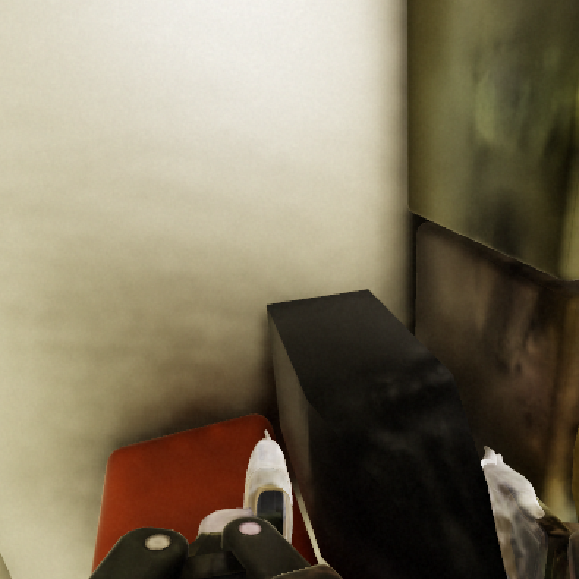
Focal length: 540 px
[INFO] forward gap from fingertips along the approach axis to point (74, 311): 1.7 inches
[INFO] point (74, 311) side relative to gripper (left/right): left
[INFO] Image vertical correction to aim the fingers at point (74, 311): up
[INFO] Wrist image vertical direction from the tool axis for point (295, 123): up
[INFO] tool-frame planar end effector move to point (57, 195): 4.3 inches to the left; 3.4 inches up
